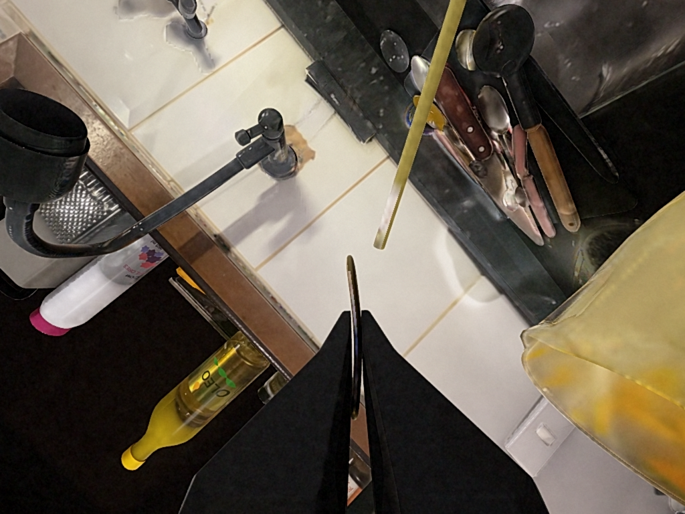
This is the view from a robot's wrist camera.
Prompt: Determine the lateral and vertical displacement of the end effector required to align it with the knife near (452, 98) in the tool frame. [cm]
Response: 12.0cm to the right / 7.3cm up

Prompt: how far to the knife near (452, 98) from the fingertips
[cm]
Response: 34.5cm

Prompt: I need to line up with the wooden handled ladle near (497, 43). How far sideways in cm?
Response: 14.1cm to the right

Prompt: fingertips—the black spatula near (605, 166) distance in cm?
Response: 32.7cm

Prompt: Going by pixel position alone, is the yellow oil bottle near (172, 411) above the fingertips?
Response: no

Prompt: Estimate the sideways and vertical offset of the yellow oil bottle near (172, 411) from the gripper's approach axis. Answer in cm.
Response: 24.6cm to the left / 30.6cm down

